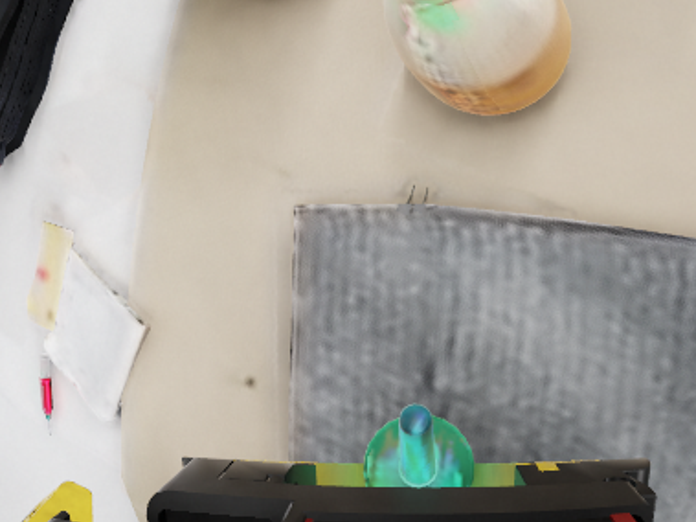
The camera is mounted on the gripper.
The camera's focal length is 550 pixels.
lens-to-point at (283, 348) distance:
28cm
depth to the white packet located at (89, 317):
34cm
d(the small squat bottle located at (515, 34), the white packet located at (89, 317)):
31cm
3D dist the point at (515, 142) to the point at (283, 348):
15cm
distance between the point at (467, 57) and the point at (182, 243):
20cm
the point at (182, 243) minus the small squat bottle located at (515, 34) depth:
14cm
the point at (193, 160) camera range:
30cm
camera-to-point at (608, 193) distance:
20cm
